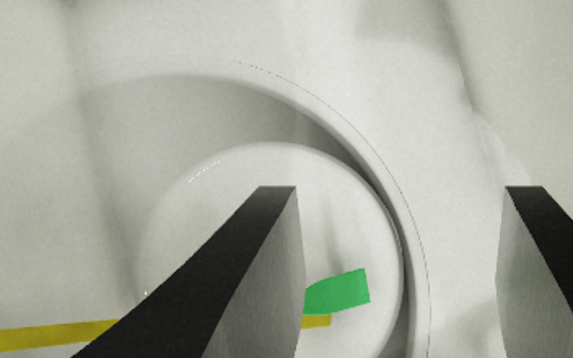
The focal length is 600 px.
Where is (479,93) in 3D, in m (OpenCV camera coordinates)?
(0.061, -0.027, 0.181)

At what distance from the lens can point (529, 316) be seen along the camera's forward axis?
7.7cm

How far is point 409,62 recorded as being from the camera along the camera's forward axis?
194 millimetres

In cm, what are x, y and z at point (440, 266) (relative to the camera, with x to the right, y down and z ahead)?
(4.9, 2.7, 18.6)

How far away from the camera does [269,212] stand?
8.8cm

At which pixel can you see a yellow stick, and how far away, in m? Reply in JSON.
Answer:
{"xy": [57, 332], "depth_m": 0.125}

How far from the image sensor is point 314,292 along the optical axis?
0.169 metres

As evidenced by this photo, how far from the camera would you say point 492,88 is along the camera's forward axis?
16.7 centimetres

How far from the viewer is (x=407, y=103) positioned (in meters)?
0.193

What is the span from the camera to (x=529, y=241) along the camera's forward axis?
75 millimetres

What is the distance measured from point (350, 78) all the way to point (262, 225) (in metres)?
0.122

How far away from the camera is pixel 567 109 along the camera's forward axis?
11.9cm

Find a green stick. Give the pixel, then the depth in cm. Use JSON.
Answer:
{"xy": [329, 288], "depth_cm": 17.3}
